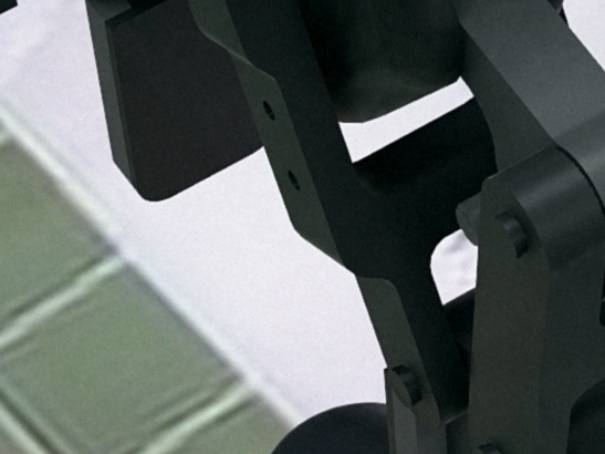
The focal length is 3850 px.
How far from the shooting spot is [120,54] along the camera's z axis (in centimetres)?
48.4

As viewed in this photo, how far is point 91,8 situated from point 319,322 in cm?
40.3

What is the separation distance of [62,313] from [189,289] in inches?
1.18

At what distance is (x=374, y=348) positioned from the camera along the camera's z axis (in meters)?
0.877

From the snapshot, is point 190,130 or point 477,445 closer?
point 477,445

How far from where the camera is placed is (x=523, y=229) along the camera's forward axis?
378mm

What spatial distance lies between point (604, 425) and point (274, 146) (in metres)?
0.047

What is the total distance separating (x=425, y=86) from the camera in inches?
15.59

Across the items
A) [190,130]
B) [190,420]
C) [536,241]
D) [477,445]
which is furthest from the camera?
[190,420]

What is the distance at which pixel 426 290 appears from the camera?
0.425m

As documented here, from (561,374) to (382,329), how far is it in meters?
0.042

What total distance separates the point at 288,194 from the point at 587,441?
0.043 meters

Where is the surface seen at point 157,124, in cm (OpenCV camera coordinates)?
(-1.9, -1.3, 49.8)

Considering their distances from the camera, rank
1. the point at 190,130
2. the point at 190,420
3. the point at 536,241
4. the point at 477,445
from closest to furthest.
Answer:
the point at 536,241
the point at 477,445
the point at 190,130
the point at 190,420

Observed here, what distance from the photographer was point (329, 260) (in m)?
0.893

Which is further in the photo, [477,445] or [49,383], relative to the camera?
[49,383]

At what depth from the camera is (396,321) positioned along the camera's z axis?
1.409 ft

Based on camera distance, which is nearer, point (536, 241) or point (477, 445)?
point (536, 241)

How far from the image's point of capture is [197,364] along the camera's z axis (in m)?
0.878

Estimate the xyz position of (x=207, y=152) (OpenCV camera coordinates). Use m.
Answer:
(-0.013, -0.010, 0.509)

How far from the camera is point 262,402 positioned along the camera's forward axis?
87.1cm

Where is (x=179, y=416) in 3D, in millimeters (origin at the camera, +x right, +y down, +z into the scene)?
(-28, 43, 870)

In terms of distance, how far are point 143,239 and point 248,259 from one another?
0.084ft
